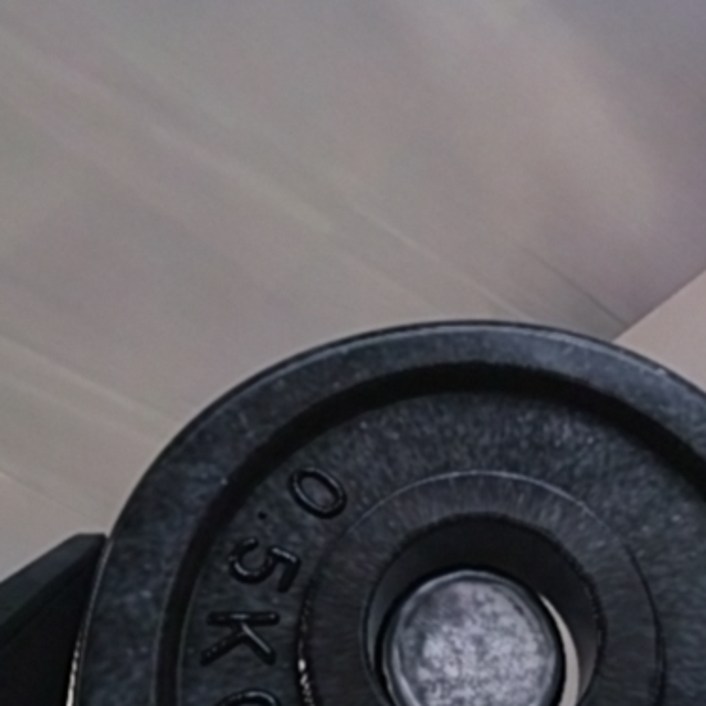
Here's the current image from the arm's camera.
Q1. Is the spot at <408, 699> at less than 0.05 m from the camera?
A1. no

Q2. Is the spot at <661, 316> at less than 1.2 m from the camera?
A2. yes

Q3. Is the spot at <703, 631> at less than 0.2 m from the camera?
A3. yes

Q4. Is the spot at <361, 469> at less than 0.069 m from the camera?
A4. no

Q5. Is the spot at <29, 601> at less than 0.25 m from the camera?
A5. yes

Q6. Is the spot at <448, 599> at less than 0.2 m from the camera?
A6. yes

